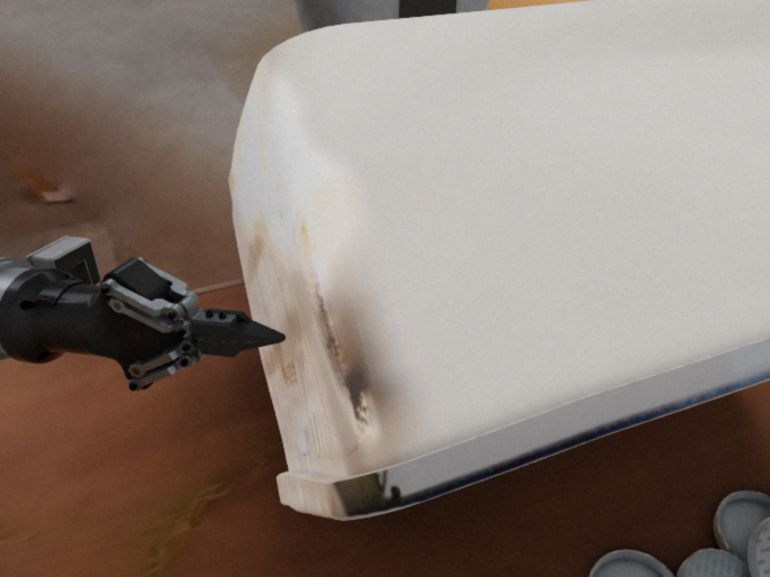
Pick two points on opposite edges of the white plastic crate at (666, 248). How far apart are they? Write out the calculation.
Real size ≈ 29.4 cm
Opposite edges: (496, 10), (642, 422)
Apparent size = sqrt((642 - 496)^2 + (422 - 10)^2) = 437 px
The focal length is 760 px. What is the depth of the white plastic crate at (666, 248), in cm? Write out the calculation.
Depth = focal length * real size / apparent size = 760 * 29.4 / 437 = 51.1 cm
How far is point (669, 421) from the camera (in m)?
0.850
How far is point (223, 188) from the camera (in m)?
2.297
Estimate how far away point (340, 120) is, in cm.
46.9
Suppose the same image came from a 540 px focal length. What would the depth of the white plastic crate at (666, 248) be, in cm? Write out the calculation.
Depth = focal length * real size / apparent size = 540 * 29.4 / 437 = 36.3 cm
